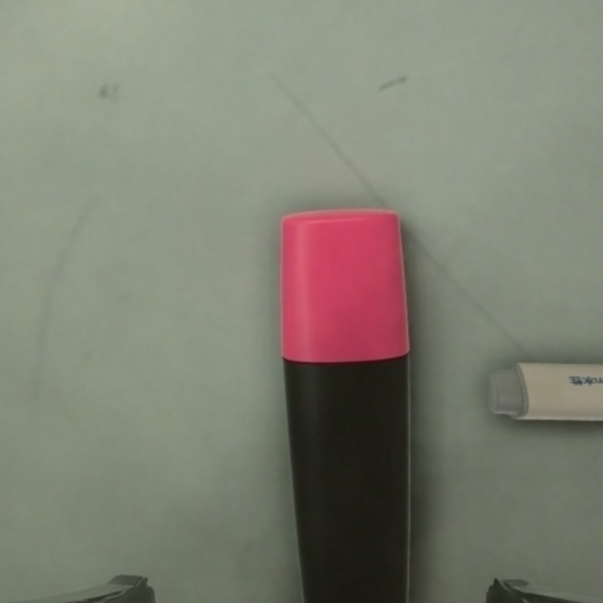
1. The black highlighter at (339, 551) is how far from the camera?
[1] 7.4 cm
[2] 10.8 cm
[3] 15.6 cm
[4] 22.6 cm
3
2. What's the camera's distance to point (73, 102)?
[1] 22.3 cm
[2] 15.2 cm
2
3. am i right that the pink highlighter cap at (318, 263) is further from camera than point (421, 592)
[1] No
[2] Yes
1
